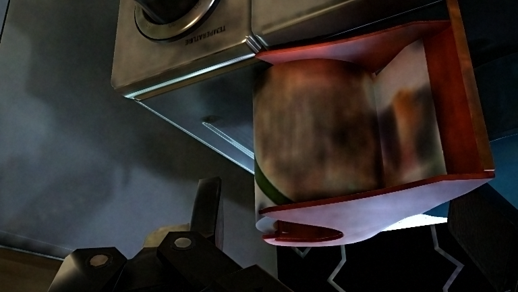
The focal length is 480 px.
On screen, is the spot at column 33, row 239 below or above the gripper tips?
below
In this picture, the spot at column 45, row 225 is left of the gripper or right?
left
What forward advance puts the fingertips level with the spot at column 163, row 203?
~156mm
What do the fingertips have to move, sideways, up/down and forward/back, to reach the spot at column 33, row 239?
left 135mm; down 52mm; forward 54mm
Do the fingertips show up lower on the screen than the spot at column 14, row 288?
no
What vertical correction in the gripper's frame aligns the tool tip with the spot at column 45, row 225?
down 50mm
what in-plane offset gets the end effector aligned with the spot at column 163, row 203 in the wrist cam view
left 89mm; down 87mm
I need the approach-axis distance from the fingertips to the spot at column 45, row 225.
~63mm
